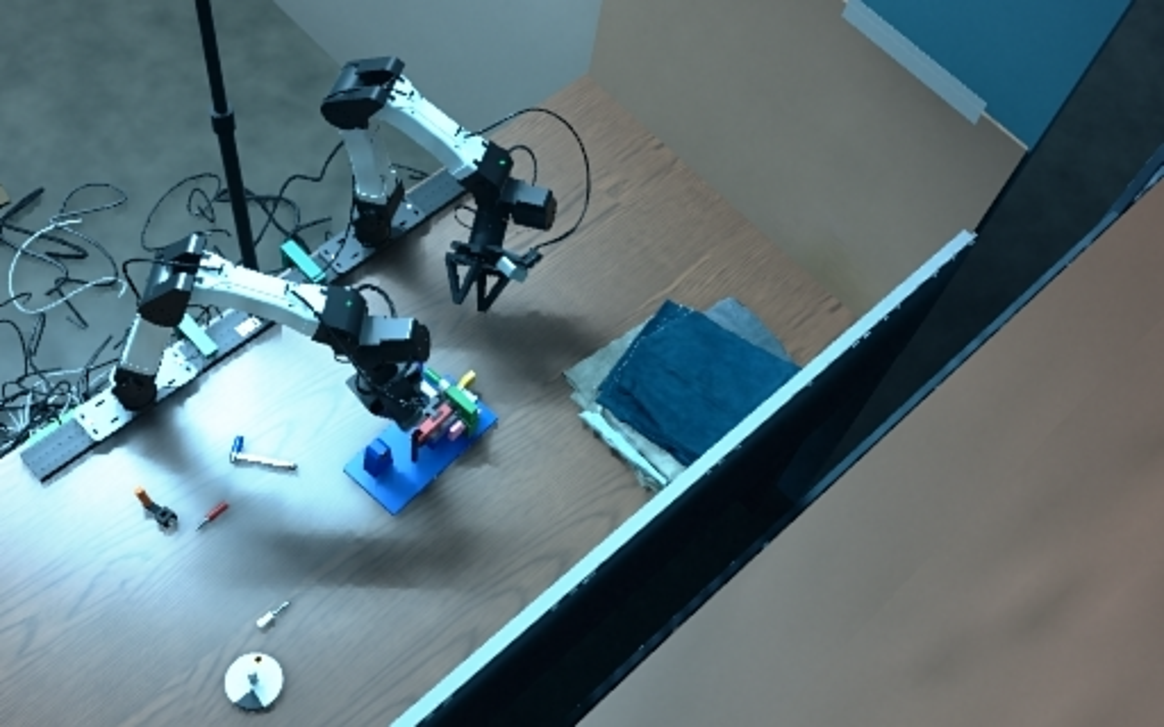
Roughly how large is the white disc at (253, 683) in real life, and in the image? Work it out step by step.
Real size ≈ 8.5 cm
Opposite edges: (253, 654), (253, 711)
Apparent size = 711 − 654 = 57 px
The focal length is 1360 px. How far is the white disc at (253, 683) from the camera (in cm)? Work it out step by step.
Depth = focal length × real size / apparent size = 1360 × 8.5 / 57 = 202.8 cm
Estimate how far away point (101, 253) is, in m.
3.249
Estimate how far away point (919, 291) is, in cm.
213.3
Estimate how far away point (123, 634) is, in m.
2.084
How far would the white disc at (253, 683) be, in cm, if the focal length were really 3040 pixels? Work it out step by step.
Depth = focal length × real size / apparent size = 3040 × 8.5 / 57 = 453.3 cm
